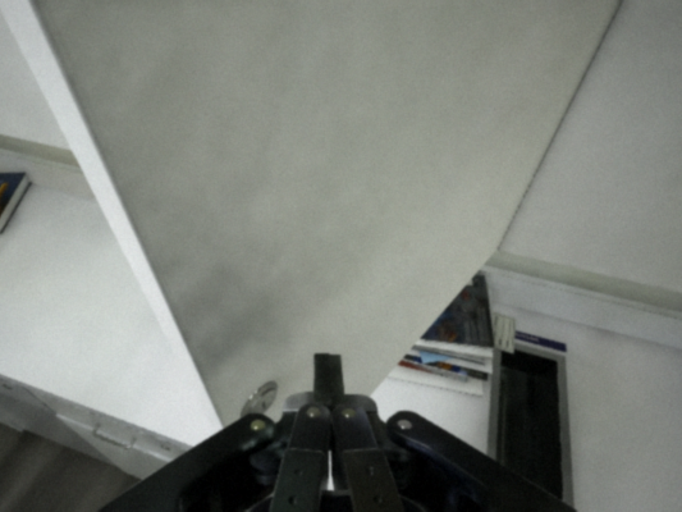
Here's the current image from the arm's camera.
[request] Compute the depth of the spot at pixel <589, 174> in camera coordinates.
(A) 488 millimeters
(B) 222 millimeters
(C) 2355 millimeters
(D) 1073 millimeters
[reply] A
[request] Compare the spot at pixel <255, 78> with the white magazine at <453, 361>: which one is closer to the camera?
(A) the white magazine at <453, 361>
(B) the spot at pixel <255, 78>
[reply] B
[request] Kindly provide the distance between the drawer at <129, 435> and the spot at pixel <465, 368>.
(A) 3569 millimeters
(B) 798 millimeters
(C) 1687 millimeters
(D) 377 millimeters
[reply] B
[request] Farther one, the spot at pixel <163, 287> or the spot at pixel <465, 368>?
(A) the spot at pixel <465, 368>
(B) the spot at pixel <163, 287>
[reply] A
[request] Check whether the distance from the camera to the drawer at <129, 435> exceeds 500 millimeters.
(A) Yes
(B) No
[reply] A
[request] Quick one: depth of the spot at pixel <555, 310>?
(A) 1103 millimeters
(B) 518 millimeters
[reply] A
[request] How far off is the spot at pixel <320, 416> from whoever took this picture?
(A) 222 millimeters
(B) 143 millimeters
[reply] B
